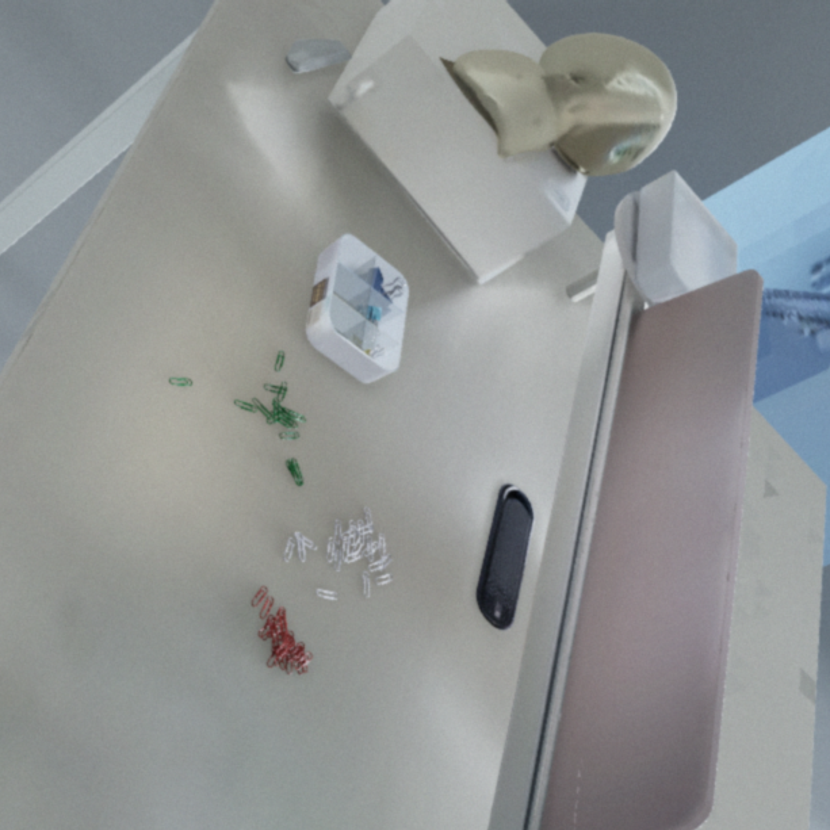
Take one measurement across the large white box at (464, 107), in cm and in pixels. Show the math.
Actual size ≈ 37.5 cm
Edges: (383, 7), (564, 229)
Size in the image = √((564 - 383)² + (229 - 7)²) = 286 px
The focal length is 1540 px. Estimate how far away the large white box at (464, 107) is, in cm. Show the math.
Distance = focal length × actual size / size in the image = 1540 × 37.5 / 286 = 201.9 cm
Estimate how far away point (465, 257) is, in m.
1.94
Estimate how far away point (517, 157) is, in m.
1.84
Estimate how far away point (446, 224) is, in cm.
191.7
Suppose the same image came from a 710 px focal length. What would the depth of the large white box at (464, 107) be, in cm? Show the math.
Distance = focal length × actual size / size in the image = 710 × 37.5 / 286 = 93.1 cm
